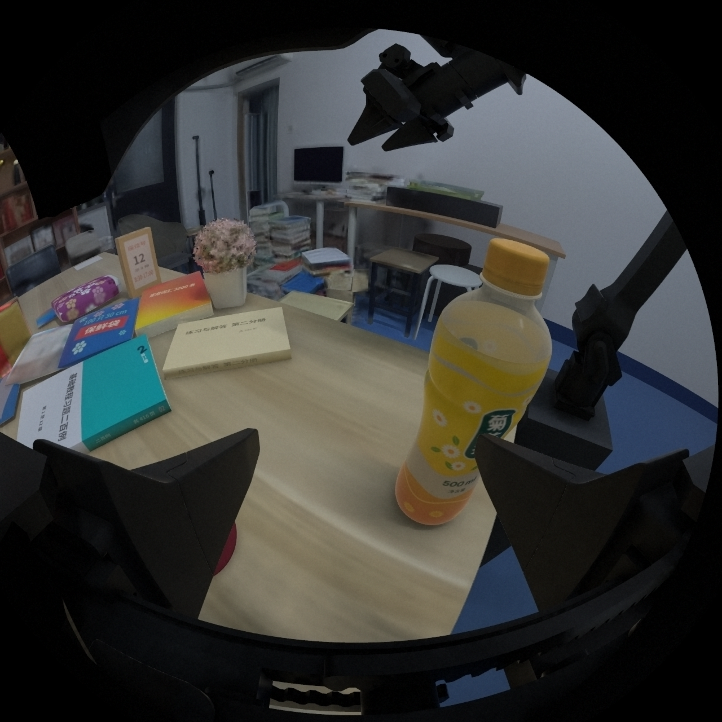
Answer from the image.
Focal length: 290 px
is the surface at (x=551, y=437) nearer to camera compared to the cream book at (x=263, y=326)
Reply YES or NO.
YES
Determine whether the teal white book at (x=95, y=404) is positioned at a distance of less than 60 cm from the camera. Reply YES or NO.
YES
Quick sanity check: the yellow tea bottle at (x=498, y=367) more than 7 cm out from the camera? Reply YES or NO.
YES
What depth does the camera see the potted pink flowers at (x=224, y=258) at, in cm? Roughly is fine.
The z-distance from the camera to the potted pink flowers at (x=224, y=258) is 43 cm.
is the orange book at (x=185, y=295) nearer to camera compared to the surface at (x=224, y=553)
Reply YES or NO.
NO
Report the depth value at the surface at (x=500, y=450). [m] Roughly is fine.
The distance between the lens and the surface at (x=500, y=450) is 0.09 m.
